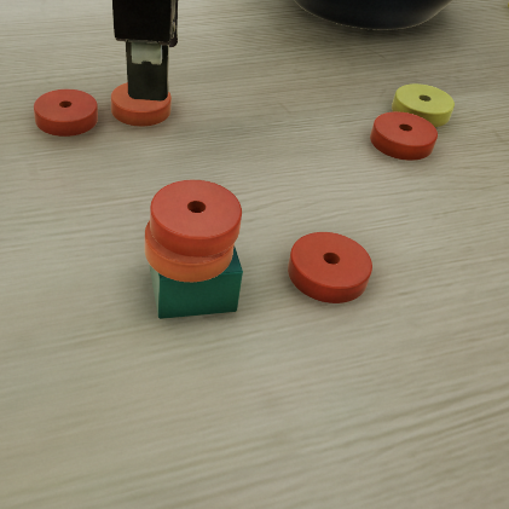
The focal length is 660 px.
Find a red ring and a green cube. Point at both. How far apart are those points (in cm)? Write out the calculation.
Red ring: at (387, 129), depth ~ 37.4 cm
Green cube: at (219, 289), depth ~ 26.8 cm
Difference across the image ~ 12.9 cm
Depth difference = 37.4 - 26.8 = 10.6 cm
Distance = sqrt(difference across the image**2 + depth difference**2) = sqrt(12.9**2 + 10.6**2) = 16.7 cm
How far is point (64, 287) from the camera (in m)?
0.29
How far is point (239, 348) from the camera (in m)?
0.27
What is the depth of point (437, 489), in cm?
22.3
